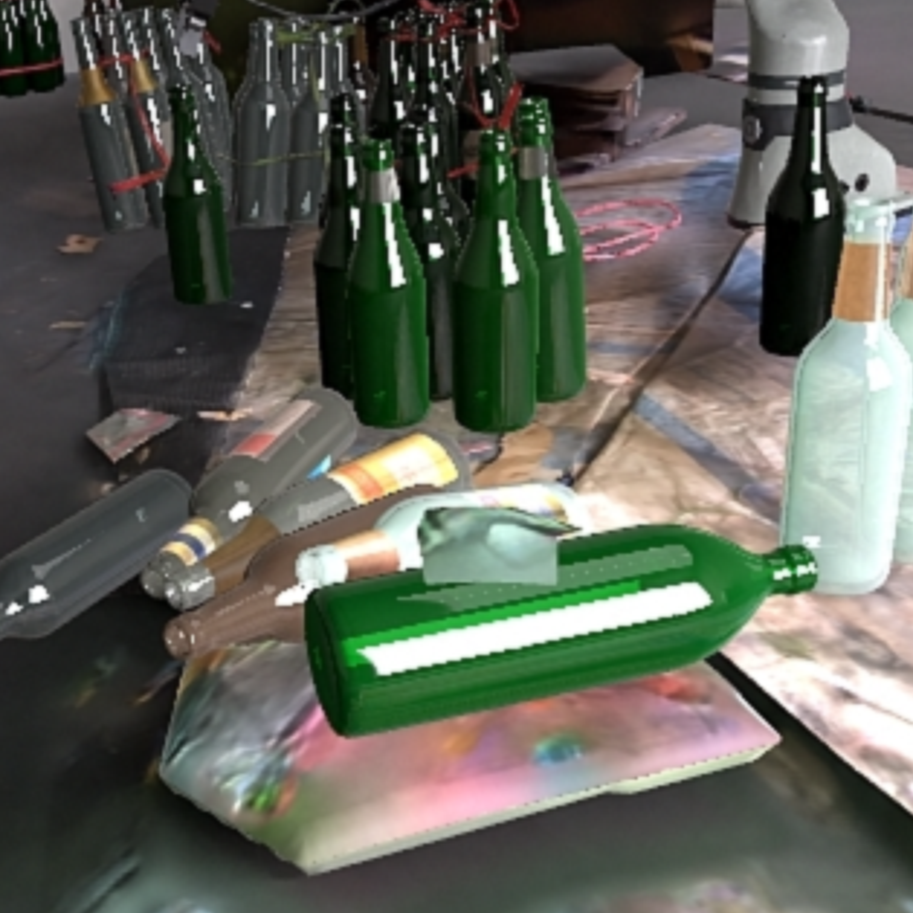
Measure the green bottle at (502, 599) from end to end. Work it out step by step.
Real size: about 26.1 cm
Edges: (307, 641), (744, 549)
Size in the image = sqrt((744 - 307)^2 + (641 - 549)^2) = 447 px
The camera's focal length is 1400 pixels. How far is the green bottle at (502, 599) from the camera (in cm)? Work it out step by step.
Depth = focal length * real size / size in the image = 1400 * 26.1 / 447 = 81.7 cm
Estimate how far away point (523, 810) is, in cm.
77.3
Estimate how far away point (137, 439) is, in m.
1.304
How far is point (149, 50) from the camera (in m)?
1.975
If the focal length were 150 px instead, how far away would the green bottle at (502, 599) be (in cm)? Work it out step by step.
Depth = focal length * real size / size in the image = 150 * 26.1 / 447 = 8.8 cm
